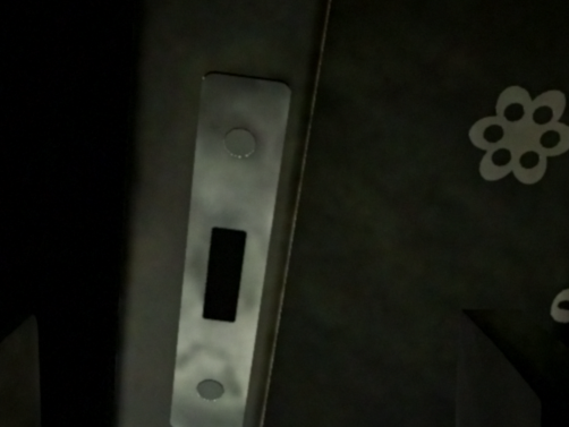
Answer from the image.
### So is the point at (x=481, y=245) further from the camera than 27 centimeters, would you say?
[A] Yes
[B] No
[B]

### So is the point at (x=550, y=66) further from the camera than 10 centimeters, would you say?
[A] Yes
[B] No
[A]

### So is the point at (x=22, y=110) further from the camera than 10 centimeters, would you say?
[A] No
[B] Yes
[B]

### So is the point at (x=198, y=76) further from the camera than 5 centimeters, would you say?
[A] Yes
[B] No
[A]

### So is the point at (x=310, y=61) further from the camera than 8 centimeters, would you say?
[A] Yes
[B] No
[A]

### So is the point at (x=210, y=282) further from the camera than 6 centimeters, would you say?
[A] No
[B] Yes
[B]

